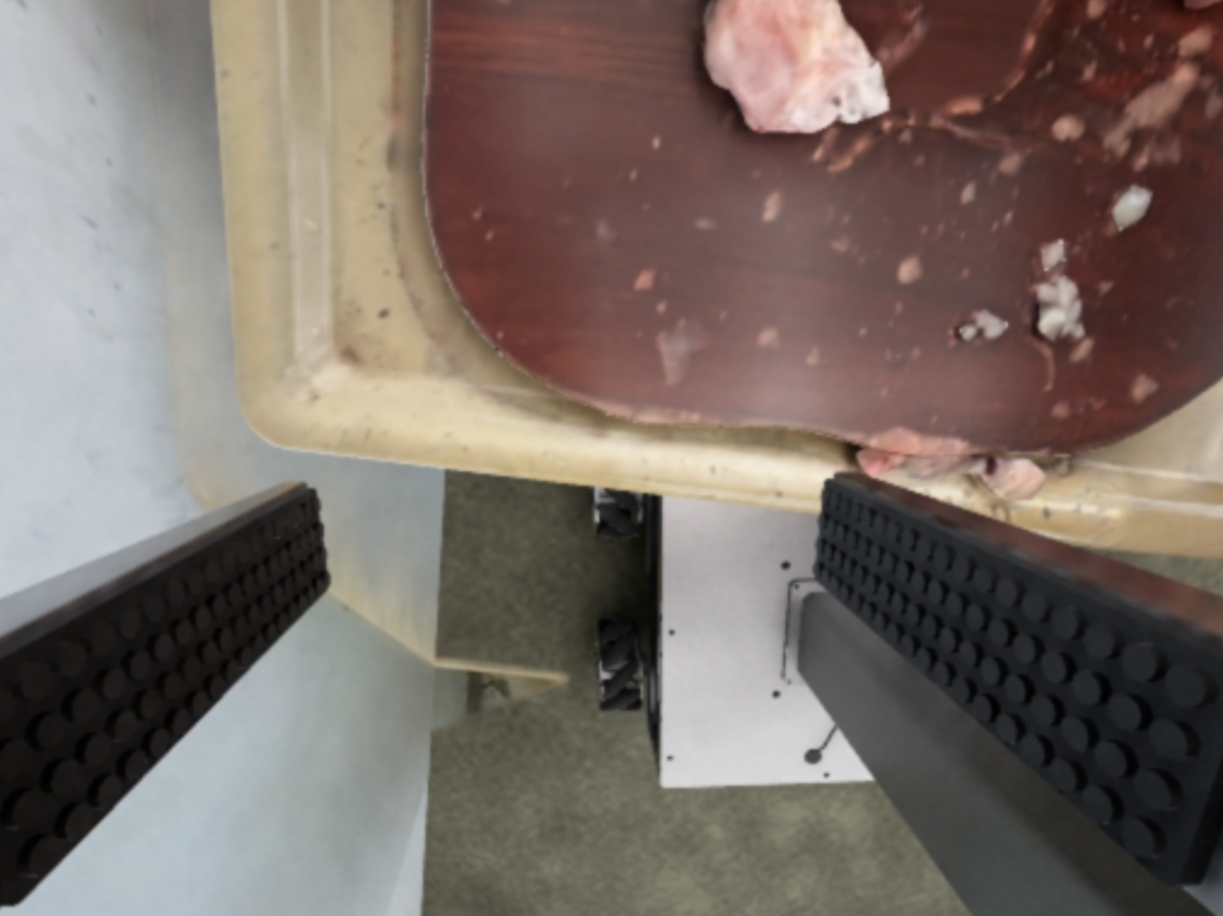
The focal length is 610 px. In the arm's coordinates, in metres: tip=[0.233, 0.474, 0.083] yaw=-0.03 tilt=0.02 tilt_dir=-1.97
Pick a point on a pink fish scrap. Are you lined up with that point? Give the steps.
Pink fish scrap: pixel (1016, 484)
Where the gripper would land: (565, 426)
Offset right in the picture ≈ 0.193 m
Offset up in the picture ≈ -0.027 m
Picture right, in the arm's axes = (cos(yaw), sin(yaw)) = (cos(-0.03), sin(-0.03)) = (1.000, -0.030)
Picture up, in the arm's axes = (-sin(yaw), cos(yaw)) = (0.030, 1.000)
Move = offset right * picture right + offset up * picture up = 0.193 * (1.000, -0.030) + (-0.027) * (0.030, 1.000) = (0.192, -0.033) m
Goal = tip + move = (0.233, 0.474) + (0.192, -0.033) = (0.425, 0.441) m
Length of the move = sqrt(0.192^2 + (-0.033)^2) = 0.195 m
Lined up (within 0.02 m)? 0.195 >= 0.02, so no
